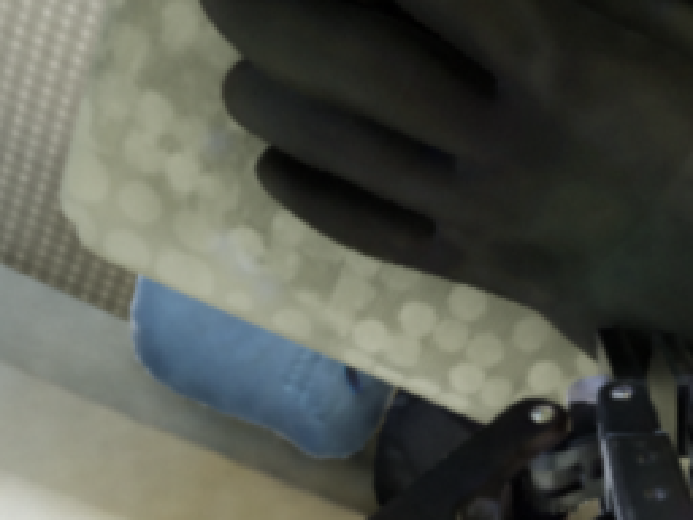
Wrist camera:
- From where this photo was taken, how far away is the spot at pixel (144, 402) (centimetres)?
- Estimated at 87.7 cm.
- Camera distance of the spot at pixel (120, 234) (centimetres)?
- Approximately 25.3 cm.
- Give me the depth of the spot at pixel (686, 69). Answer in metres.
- About 0.122 m from the camera.
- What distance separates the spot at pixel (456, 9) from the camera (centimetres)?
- Looks like 13.1 cm.
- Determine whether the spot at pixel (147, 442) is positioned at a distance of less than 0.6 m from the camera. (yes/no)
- no
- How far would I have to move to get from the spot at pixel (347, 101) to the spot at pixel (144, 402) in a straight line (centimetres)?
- Approximately 79.7 cm.
